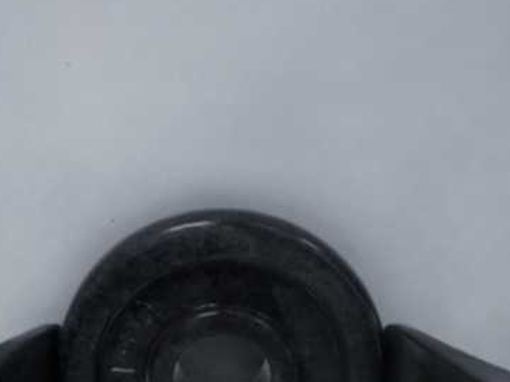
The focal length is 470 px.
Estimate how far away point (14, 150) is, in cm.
13.5
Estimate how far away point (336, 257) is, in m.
0.12
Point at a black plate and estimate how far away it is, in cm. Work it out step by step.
Location: (316, 351)
Opposite edges: (57, 343), (384, 339)
Size in the image = sqrt((384 - 57)^2 + (343 - 339)^2) = 327 px
True size ≈ 8.9 cm
Depth = focal length * true size / size in the image = 470 * 8.9 / 327 = 12.8 cm
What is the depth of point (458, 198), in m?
0.14
